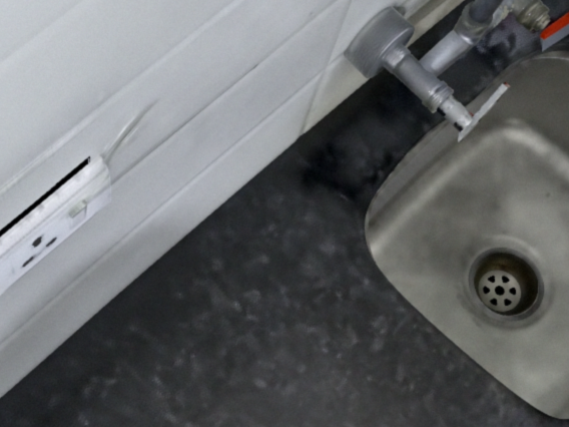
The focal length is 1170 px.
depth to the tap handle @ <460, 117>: 1.188 m
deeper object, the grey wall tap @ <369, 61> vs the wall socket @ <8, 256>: the grey wall tap
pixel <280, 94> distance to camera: 1.139 m
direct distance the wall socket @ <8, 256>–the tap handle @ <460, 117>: 0.524 m
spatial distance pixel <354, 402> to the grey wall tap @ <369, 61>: 0.352 m
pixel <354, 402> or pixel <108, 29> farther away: pixel <354, 402>
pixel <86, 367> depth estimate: 1.194 m
